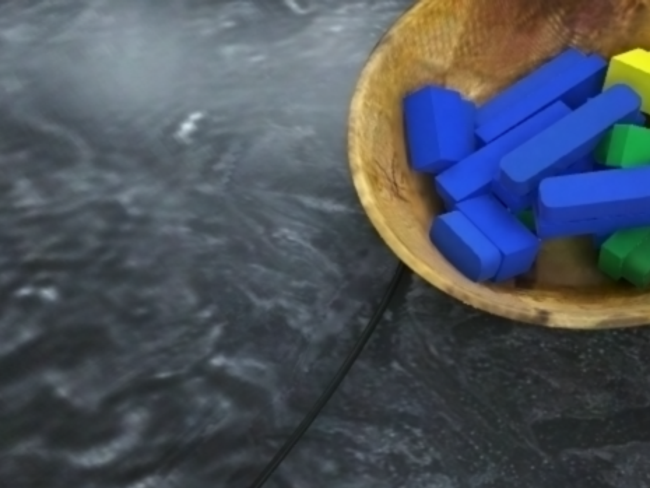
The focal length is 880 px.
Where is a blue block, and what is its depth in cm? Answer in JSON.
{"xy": [554, 155], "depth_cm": 66.9}
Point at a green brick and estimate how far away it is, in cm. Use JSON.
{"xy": [628, 248], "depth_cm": 66.3}
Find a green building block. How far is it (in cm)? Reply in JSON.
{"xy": [635, 139], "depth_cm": 65.3}
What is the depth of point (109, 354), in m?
0.737
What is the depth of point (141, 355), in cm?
73.2
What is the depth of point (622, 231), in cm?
67.2
